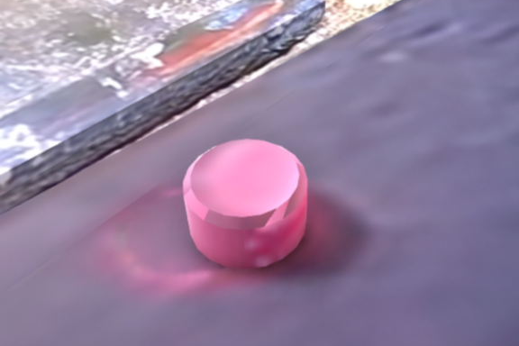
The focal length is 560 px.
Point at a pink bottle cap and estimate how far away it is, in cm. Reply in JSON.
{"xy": [229, 219], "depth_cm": 12.3}
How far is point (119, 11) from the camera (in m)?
1.857
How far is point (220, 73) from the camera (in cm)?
158.6
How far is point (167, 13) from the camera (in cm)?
184.8
